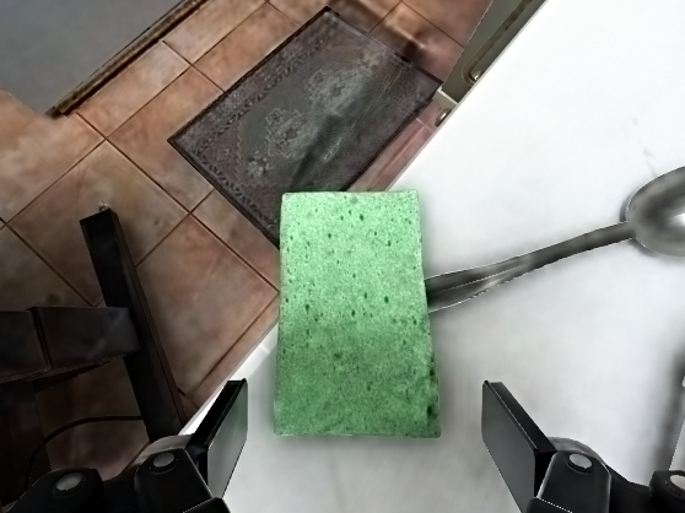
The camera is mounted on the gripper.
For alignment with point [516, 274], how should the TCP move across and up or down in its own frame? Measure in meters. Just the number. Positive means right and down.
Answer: (0.08, -0.03)
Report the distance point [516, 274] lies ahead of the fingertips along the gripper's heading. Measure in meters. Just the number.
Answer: 0.05
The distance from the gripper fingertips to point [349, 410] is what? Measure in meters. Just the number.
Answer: 0.02
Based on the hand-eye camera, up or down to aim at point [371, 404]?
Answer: down
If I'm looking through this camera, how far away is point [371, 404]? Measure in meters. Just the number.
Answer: 0.16
